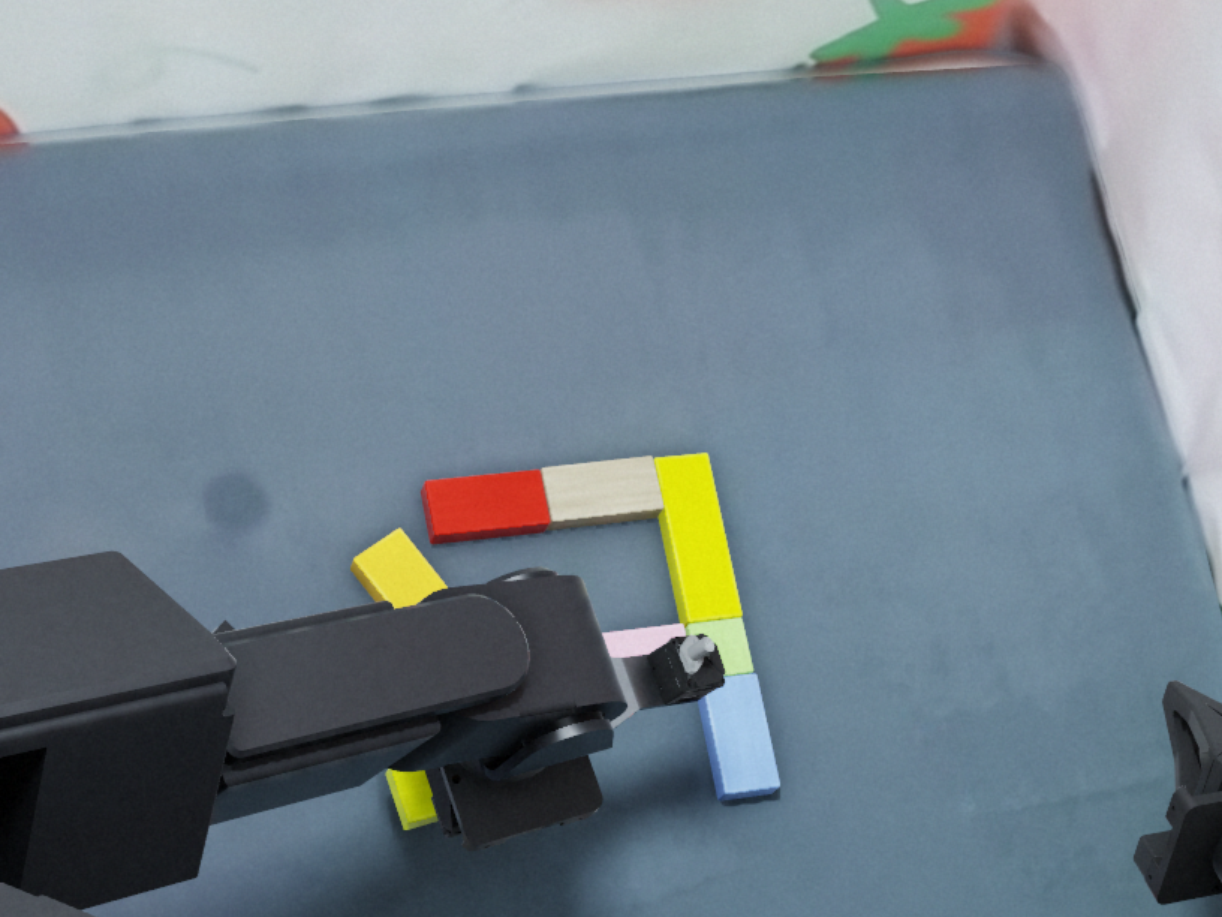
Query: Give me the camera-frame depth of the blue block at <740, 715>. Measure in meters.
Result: 1.3
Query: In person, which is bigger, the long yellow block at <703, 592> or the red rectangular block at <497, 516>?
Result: long yellow block
